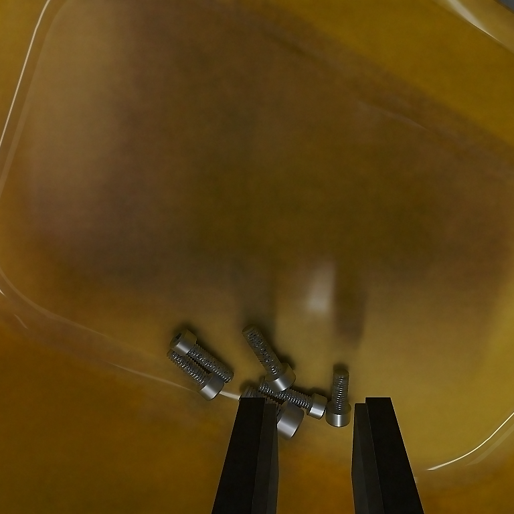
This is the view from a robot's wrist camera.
| the point at (74, 5) vertical displacement from fingertip boresight, wrist camera (m) | up by 0.110 |
| the silver screw at (332, 416) sideways correction (m) | right by 0.007 |
| pre-approach end effector alignment for the point at (319, 63) (m) | right by 0.001, up by 0.096 |
